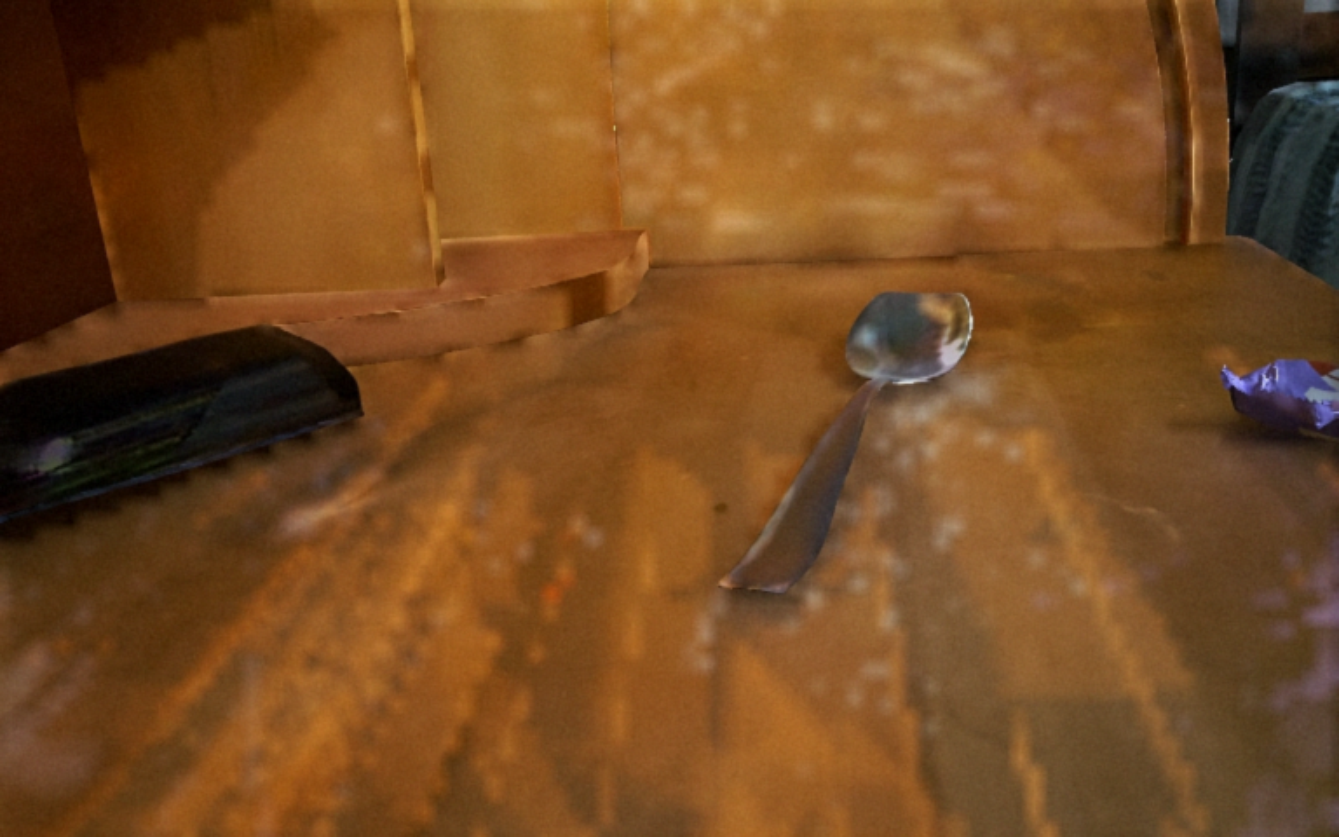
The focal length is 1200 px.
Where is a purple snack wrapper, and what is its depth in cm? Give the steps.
Position in the image: (1285, 386)
Opposite edges: (1279, 359), (1279, 430)
Span in pixels = 430 - 359 = 71 px
Actual span ≈ 1.9 cm
Distance = focal length * actual span / span in pixels = 1200 * 1.9 / 71 = 32.1 cm
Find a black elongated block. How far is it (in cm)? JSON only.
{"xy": [65, 431], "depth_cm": 32.2}
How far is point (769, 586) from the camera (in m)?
0.252
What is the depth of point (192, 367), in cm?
36.6
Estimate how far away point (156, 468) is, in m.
0.336
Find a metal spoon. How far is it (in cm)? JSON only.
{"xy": [891, 323], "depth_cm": 42.0}
